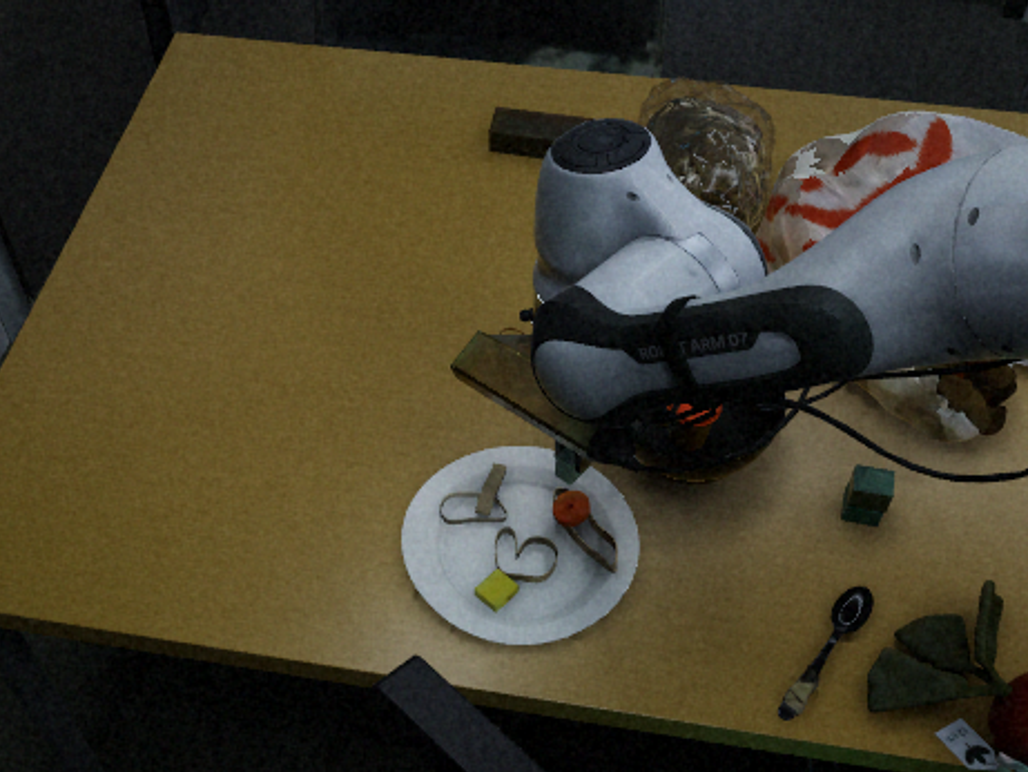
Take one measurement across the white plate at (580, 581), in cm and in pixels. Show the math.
Actual span ≈ 22.8 cm
Edges: (401, 545), (639, 545)
Apparent span = 639 - 401 = 238 px
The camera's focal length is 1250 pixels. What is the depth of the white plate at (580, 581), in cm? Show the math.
Depth = focal length * actual span / apparent span = 1250 * 22.8 / 238 = 119.7 cm
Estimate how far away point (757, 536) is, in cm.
121.6
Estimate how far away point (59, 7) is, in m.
2.517
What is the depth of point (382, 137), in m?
1.572
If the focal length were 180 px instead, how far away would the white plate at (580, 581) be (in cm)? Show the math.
Depth = focal length * actual span / apparent span = 180 * 22.8 / 238 = 17.2 cm
